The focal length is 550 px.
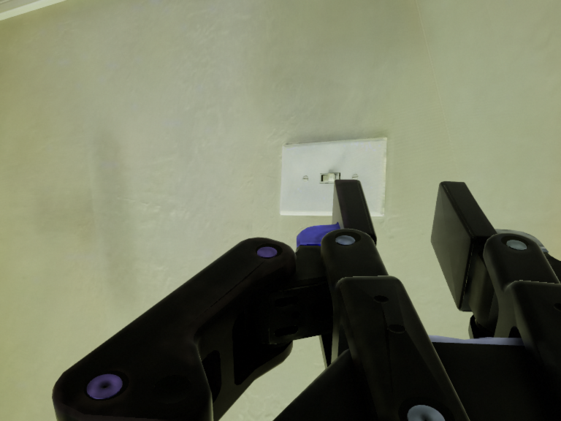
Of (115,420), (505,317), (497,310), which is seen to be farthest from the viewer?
(497,310)

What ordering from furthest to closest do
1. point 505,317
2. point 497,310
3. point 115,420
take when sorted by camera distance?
1. point 497,310
2. point 505,317
3. point 115,420

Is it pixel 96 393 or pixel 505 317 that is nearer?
pixel 96 393

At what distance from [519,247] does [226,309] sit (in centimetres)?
6.7

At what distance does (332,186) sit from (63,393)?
0.518 metres

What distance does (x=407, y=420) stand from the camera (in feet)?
0.235

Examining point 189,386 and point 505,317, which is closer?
point 189,386

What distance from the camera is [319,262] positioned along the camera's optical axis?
0.415ft

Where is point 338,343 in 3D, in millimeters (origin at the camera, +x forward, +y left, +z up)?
(103, -11, -25)

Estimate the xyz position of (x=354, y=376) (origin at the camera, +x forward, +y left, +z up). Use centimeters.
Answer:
(8.9, -1.2, -2.7)

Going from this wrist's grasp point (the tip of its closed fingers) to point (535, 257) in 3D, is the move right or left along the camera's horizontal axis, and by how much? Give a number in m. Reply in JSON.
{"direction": "right", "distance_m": 0.019}

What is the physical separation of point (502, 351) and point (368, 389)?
0.101 feet

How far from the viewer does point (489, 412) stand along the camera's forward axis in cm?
8.3

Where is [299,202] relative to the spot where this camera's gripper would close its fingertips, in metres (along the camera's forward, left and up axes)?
(0.438, 0.015, 0.009)

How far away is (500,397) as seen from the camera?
8.6 cm

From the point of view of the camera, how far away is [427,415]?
0.072m

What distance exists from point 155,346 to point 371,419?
0.121 ft

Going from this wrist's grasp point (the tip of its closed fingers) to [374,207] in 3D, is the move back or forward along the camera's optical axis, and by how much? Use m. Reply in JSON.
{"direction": "forward", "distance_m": 0.388}

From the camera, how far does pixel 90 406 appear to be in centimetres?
8.0

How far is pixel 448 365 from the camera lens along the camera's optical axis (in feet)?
0.302

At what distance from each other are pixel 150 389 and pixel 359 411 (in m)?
0.031

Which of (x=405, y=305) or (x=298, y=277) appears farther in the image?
(x=298, y=277)

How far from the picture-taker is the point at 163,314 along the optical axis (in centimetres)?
9.9

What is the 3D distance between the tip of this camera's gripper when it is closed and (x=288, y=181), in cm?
45.1

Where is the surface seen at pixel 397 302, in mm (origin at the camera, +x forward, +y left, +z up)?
(94, -20, -16)

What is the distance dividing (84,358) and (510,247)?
0.091 m

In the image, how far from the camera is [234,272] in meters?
0.112
